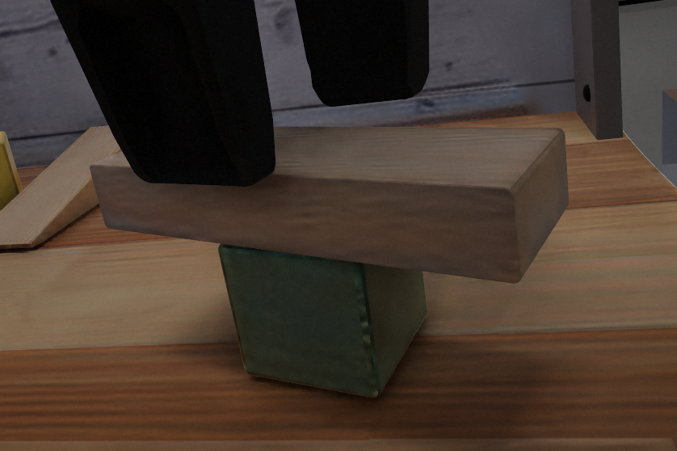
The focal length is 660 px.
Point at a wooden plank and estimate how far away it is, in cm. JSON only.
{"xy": [327, 195], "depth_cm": 10.7}
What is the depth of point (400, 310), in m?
0.129
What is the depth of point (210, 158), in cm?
10.5
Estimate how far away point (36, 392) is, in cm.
14.1
